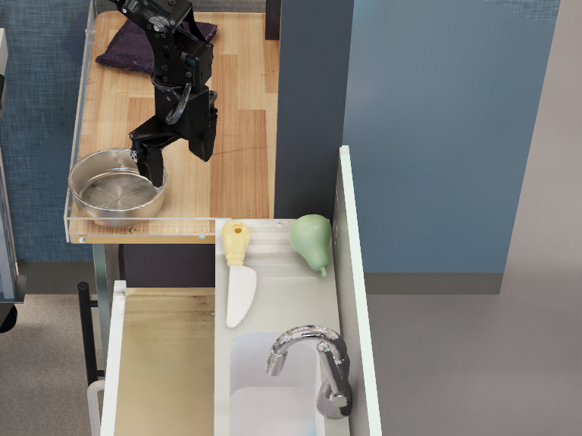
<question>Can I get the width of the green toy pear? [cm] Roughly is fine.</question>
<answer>4 centimetres</answer>
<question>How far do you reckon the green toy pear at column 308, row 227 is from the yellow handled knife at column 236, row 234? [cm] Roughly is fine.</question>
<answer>7 centimetres</answer>
